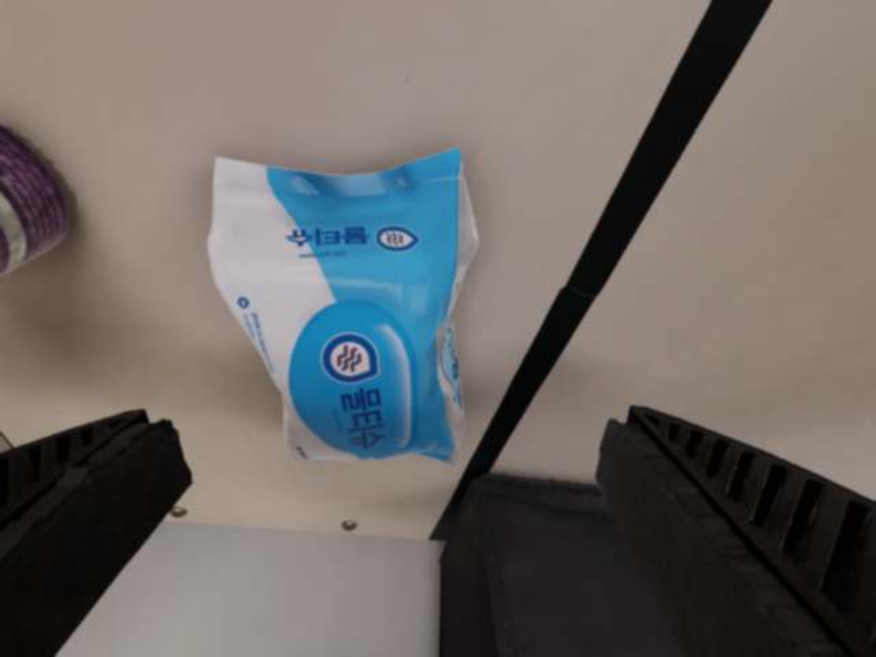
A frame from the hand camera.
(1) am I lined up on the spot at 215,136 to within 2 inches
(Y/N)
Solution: N.
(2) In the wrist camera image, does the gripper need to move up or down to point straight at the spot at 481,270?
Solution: Up.
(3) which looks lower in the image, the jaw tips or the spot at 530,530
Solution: The spot at 530,530.
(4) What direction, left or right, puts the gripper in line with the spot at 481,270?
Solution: Right.
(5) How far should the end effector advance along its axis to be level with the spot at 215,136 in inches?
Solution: About 2.9 inches.
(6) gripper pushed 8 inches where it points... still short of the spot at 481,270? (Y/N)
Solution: N.
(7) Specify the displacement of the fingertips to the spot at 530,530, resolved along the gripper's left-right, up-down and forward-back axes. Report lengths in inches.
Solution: 3.0 inches to the right, 6.7 inches down and 4.7 inches forward.
